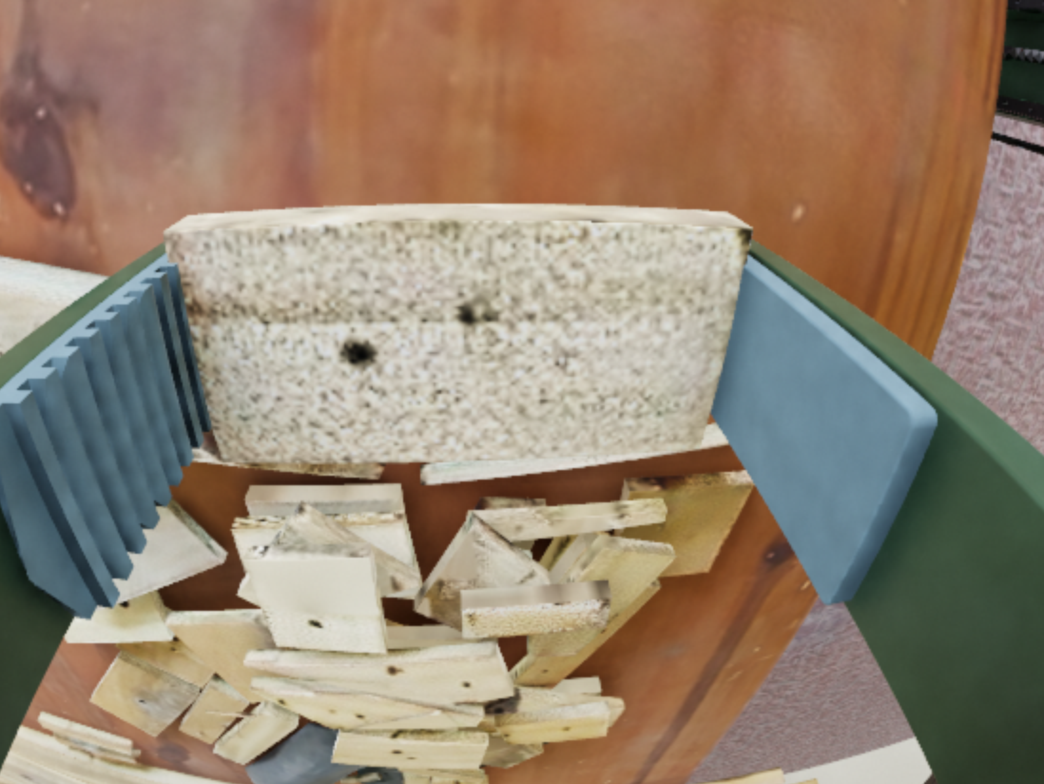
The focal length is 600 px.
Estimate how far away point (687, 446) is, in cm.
8.2
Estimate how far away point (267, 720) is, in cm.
26.2
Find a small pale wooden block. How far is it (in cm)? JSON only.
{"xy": [276, 333], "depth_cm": 7.2}
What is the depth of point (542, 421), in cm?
7.9
